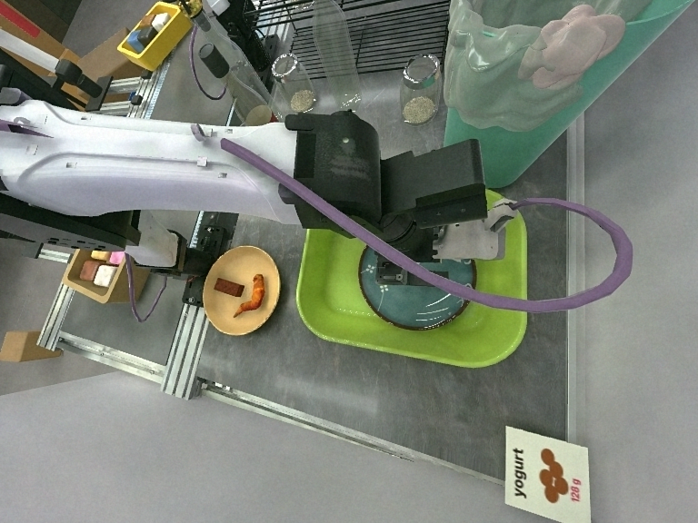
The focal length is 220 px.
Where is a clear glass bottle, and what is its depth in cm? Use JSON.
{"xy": [344, 90], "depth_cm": 49.7}
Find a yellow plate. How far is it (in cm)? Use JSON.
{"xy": [216, 304], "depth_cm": 52.7}
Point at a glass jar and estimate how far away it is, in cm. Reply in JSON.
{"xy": [427, 102], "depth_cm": 44.2}
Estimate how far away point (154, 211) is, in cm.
66.1
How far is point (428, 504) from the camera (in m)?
0.319
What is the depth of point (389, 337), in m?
0.375
